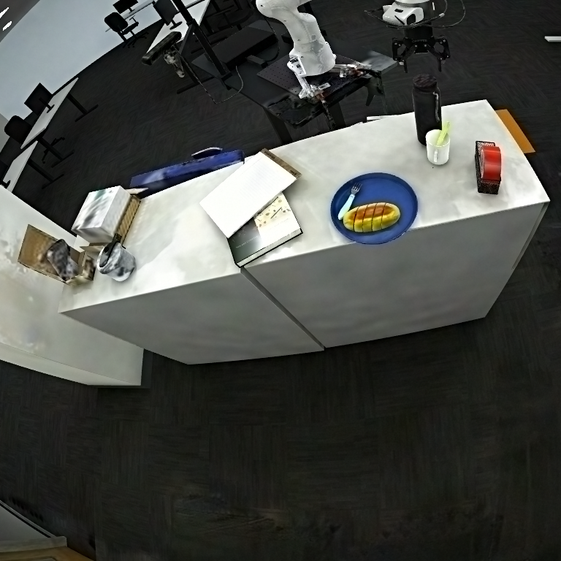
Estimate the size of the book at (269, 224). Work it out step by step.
Actual span ≈ 21.3 cm
Endpoints: (229, 247), (292, 212)
Span in pixels = sqrt((292 - 229)^2 + (247 - 212)^2) = 72 px
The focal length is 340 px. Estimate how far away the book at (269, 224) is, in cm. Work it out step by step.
Distance from the camera = focal length * actual span / span in pixels = 340 * 21.3 / 72 = 100.6 cm
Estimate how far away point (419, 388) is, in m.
1.564
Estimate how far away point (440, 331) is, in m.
1.634
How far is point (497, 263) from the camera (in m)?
1.002
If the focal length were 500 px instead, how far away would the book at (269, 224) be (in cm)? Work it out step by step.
Distance from the camera = focal length * actual span / span in pixels = 500 * 21.3 / 72 = 147.9 cm
